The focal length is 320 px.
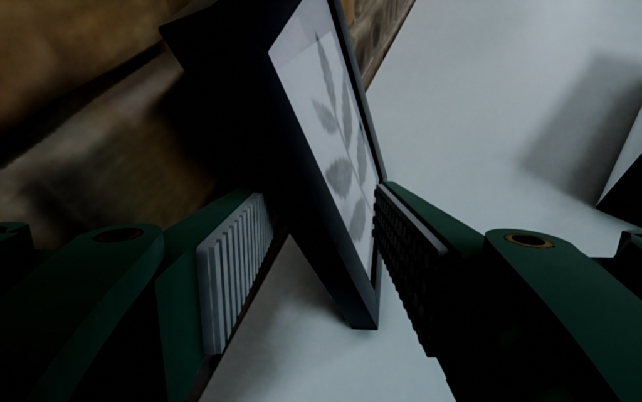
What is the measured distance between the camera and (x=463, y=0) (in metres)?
0.49

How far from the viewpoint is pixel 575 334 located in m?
0.03

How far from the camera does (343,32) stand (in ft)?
0.51

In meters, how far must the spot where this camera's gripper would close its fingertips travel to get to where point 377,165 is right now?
0.10

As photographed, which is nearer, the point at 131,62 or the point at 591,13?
the point at 131,62

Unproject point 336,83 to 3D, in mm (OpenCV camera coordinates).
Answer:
(7, -53, 148)

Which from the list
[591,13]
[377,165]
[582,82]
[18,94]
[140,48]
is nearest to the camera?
[18,94]

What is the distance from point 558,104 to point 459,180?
148 mm

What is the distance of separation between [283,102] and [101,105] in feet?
0.16

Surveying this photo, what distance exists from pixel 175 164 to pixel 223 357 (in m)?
0.11

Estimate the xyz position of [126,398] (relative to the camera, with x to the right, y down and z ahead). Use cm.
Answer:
(-2.7, 2.8, 4.5)

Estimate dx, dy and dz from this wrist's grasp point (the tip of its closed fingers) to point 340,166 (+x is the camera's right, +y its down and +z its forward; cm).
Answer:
(0.8, -1.9, 1.7)

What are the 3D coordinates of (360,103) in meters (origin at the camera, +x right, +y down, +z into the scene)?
(0.022, -0.054, 0.181)

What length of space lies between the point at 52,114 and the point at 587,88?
1.332 feet

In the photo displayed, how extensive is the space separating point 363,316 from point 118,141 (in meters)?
0.12

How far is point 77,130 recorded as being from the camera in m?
0.08

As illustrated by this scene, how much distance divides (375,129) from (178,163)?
0.680ft

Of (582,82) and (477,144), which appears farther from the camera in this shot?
(582,82)

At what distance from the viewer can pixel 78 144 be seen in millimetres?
80

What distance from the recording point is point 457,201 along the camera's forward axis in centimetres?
22.5

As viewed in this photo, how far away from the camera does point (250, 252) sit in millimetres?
85

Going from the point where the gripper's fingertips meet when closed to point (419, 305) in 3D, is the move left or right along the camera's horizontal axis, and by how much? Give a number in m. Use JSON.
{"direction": "right", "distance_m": 0.019}

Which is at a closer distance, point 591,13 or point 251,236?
point 251,236

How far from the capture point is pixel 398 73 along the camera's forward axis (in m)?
0.35

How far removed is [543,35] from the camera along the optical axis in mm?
396

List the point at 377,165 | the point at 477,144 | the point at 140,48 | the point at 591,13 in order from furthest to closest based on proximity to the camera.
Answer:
1. the point at 591,13
2. the point at 477,144
3. the point at 377,165
4. the point at 140,48

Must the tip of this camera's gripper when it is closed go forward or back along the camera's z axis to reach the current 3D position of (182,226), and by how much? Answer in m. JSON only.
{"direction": "back", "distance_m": 0.058}
